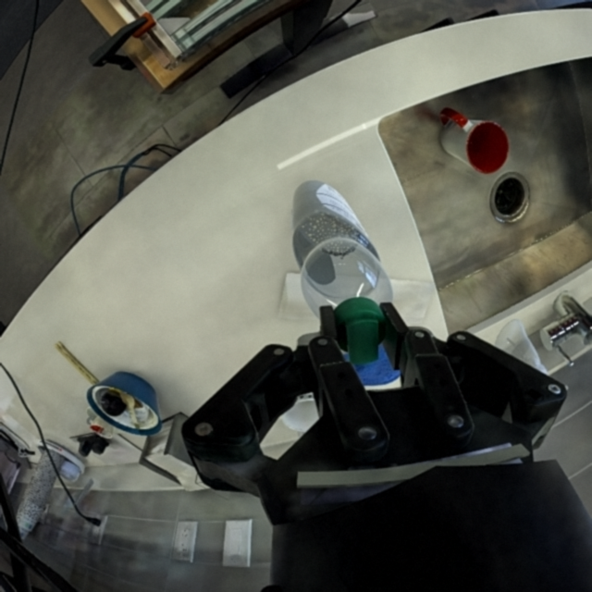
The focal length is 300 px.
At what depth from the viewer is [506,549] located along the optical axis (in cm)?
2.3

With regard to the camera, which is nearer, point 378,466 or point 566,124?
point 378,466

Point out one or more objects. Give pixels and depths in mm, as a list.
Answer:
- blue bowl (135, 382): 533 mm
- mug (479, 139): 433 mm
- faucet lever handle (549, 333): 419 mm
- dish soap bottle (339, 269): 166 mm

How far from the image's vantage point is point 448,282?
2.073 feet

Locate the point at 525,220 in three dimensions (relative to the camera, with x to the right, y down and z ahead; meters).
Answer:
(0.533, -0.175, 0.549)

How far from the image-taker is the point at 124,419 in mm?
581

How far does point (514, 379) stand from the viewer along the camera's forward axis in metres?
0.09

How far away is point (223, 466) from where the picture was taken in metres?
0.08

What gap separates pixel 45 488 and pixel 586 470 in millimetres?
1525

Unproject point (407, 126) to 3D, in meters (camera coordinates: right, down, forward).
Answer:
(0.197, -0.300, 0.454)

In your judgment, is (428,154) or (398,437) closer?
(398,437)

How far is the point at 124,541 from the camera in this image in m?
0.58

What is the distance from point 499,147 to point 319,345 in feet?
1.65

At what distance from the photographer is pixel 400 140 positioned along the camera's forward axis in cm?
47.0

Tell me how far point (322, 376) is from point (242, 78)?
113.7 centimetres

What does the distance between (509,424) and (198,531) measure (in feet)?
2.52

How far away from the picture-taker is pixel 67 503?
0.80 metres
